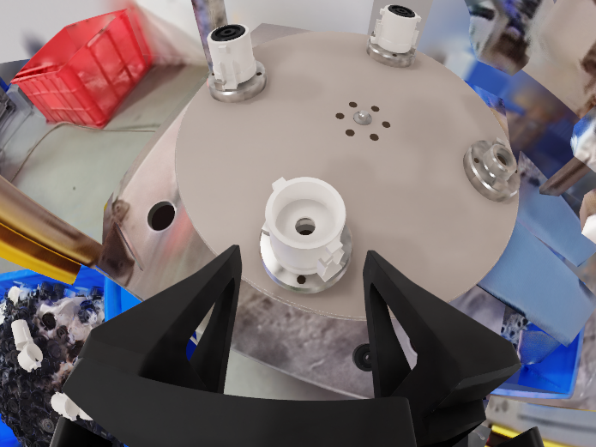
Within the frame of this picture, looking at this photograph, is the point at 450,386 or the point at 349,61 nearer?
the point at 450,386

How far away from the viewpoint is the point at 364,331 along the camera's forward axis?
0.864 feet

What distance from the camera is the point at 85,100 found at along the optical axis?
1.032 m

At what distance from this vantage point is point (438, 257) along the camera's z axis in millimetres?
165

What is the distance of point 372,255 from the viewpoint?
0.356 ft

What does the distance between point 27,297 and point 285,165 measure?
1.907 feet

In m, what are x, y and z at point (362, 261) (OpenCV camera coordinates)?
(0.040, 0.023, 0.165)

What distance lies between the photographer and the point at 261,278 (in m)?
0.162

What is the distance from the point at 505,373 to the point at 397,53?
0.290 meters

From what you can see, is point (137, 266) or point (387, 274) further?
point (137, 266)

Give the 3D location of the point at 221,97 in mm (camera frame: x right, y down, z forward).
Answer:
(-67, -108, 214)

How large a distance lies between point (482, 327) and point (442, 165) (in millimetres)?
170

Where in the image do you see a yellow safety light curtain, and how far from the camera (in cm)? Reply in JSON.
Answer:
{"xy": [33, 247], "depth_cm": 18.5}

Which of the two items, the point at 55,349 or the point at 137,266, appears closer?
the point at 137,266

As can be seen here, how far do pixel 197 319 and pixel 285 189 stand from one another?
0.071 metres

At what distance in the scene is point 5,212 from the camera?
144 mm

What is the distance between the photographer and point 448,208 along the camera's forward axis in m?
0.178

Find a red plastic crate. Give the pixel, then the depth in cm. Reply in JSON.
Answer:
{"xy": [75, 91], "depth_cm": 94.1}

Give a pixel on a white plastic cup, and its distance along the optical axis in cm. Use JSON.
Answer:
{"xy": [318, 194], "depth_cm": 13.0}

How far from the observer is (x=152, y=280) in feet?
0.933
